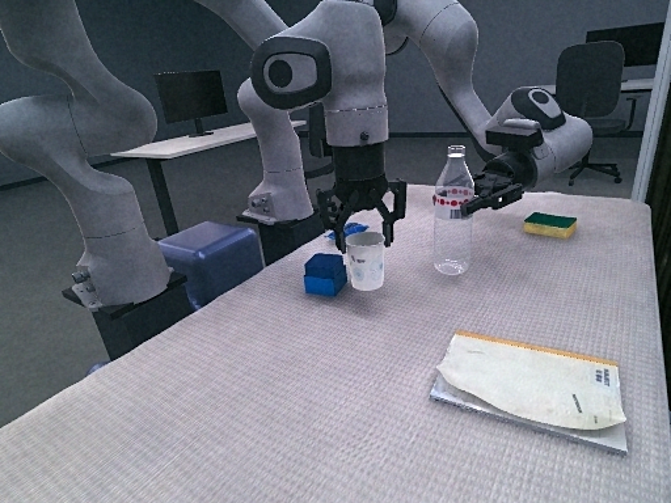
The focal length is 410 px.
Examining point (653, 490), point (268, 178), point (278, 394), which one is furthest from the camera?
point (268, 178)

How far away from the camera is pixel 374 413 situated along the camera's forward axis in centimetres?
49.7

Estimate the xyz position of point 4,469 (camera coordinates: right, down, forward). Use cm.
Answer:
(-38.3, 25.3, 47.4)

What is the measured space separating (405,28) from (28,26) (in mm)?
672

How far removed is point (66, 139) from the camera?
0.680 metres

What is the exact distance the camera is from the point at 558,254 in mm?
827

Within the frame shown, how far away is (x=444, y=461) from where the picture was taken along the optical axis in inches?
16.83

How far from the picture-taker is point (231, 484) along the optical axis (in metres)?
0.429

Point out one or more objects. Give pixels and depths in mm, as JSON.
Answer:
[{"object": "white paper cup", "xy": [370, 274], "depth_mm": 641}, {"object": "clear plastic bottle", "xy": [447, 241], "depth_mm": 706}, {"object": "white notebook", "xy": [545, 387], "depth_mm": 495}, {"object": "blue block", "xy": [329, 280], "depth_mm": 747}]

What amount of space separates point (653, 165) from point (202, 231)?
1402 millimetres

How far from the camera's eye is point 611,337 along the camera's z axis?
0.580m

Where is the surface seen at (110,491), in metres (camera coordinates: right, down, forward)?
(-0.238, 0.255, 0.434)

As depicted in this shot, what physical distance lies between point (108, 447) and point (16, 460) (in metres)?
0.107

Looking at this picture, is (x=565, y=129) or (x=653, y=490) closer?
(x=653, y=490)

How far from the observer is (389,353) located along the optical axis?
23.49 inches

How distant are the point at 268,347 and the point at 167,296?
0.322 metres

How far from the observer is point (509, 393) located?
19.32 inches

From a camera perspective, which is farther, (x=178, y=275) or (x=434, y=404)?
(x=178, y=275)
